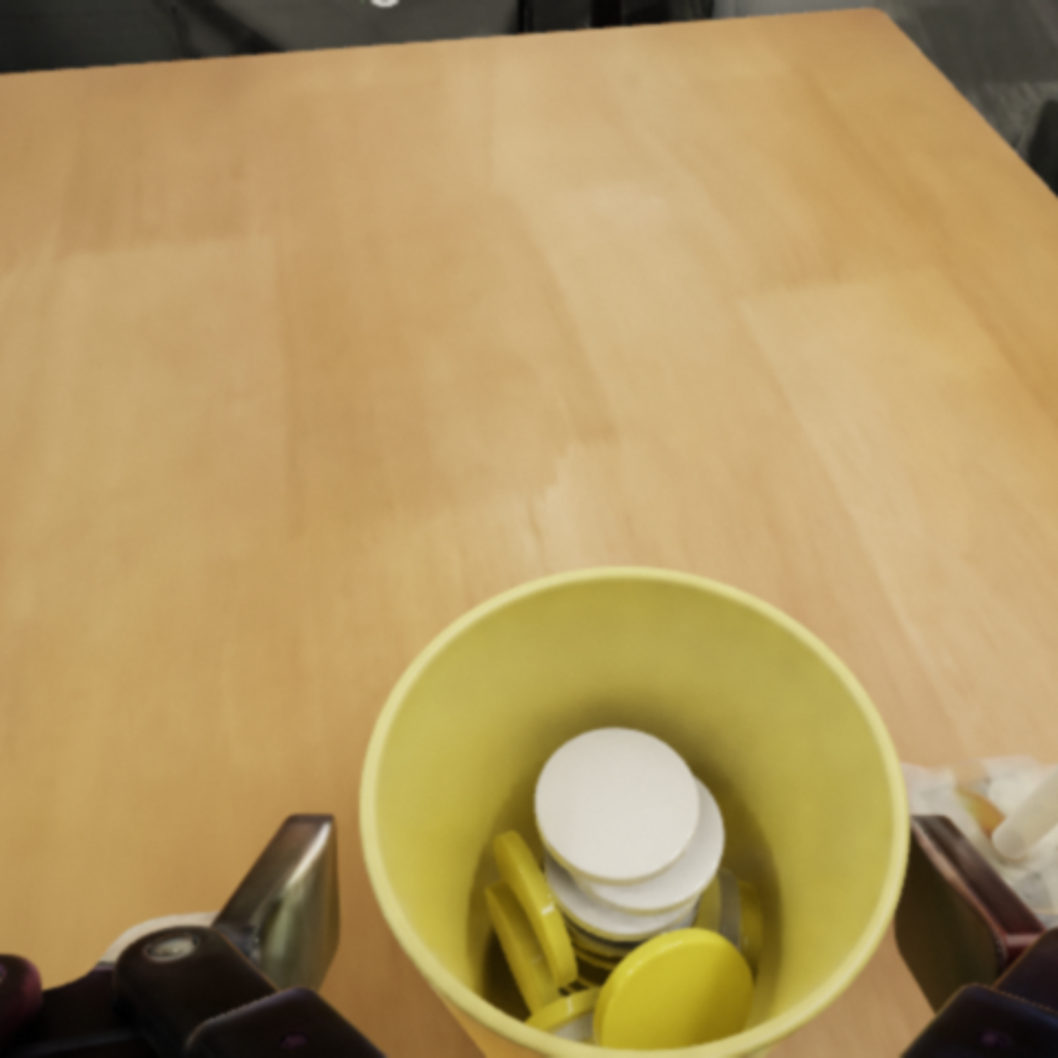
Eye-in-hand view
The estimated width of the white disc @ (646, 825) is 2.8 centimeters.
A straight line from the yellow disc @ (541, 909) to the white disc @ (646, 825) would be 2.3 centimeters long.
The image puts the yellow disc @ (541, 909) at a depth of 18.0 centimeters.
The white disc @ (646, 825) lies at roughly 18.0 centimeters from the camera.
